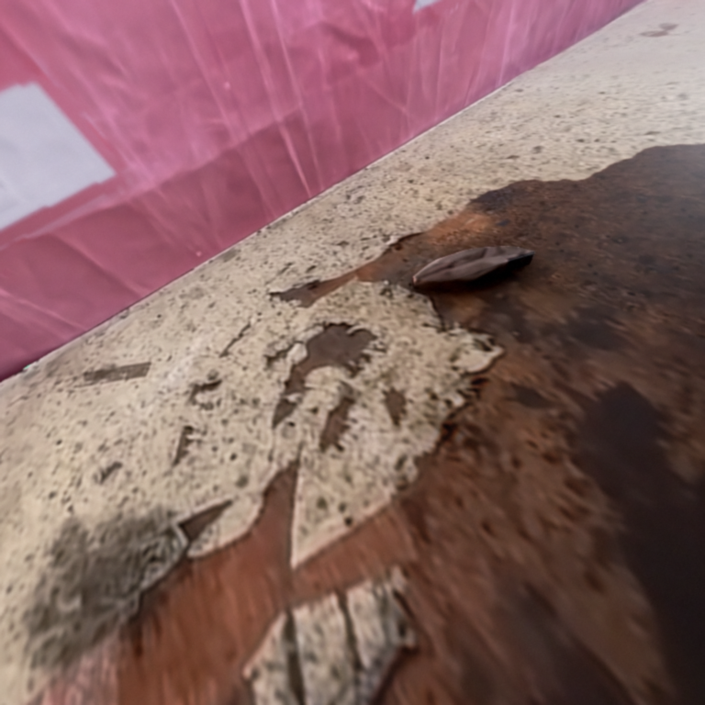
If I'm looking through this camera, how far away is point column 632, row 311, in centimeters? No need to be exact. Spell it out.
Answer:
twelve centimetres
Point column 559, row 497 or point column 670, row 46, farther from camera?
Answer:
point column 670, row 46
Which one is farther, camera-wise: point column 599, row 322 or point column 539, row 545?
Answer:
point column 599, row 322
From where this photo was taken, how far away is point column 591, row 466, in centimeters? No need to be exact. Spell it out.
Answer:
nine centimetres
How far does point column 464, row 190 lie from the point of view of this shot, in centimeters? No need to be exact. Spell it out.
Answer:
twenty-one centimetres
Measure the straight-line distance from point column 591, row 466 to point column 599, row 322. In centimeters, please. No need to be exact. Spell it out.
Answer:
seven centimetres
